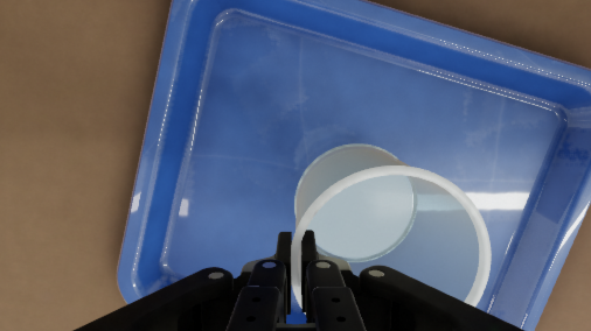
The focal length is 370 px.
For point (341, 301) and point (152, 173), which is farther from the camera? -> point (152, 173)
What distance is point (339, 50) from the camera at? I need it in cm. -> 27 cm
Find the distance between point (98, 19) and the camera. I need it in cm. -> 27 cm
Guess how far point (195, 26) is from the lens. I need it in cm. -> 25 cm
